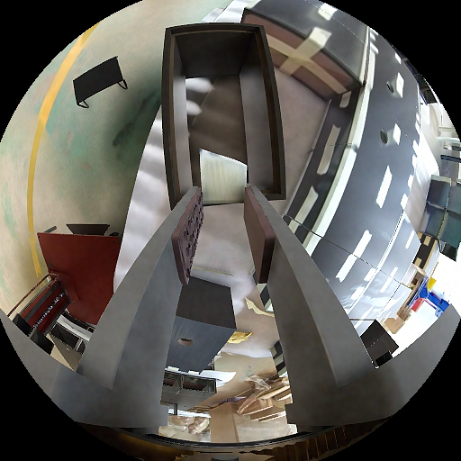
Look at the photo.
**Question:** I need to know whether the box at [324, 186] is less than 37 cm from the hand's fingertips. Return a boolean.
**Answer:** true

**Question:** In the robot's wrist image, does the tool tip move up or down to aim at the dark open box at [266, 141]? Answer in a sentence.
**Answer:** For the fingers to point right at the dark open box at [266, 141], the wrist-cam view says move up.

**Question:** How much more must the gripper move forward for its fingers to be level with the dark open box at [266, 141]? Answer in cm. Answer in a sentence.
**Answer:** The fingertips would come level with the dark open box at [266, 141] after a forward move of 8.7 cm.

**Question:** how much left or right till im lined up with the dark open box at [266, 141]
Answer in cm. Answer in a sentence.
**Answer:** The sideways correction needed to align the end effector with the dark open box at [266, 141] is 4.4 cm right.

